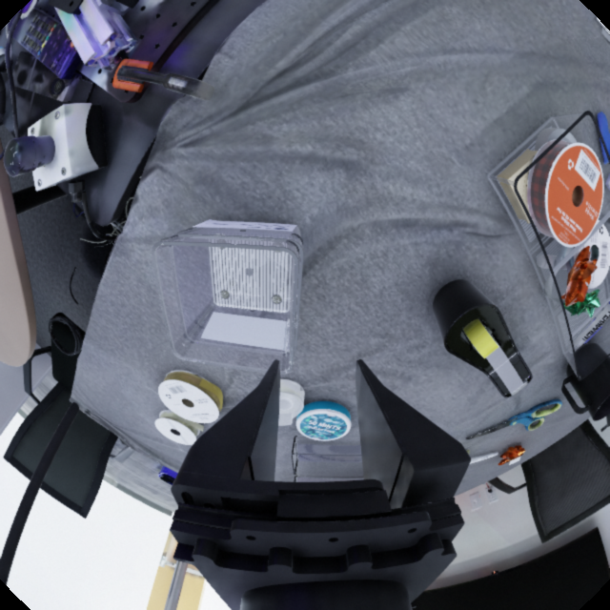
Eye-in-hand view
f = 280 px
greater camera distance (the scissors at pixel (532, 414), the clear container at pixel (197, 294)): The scissors.
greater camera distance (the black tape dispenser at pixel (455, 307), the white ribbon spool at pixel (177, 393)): The white ribbon spool.
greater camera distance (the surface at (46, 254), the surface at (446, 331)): The surface at (46, 254).
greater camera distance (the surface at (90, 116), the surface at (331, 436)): The surface at (331, 436).
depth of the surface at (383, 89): 18.1 cm.
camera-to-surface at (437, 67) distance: 16.2 cm.
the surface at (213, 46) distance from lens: 16.3 cm.
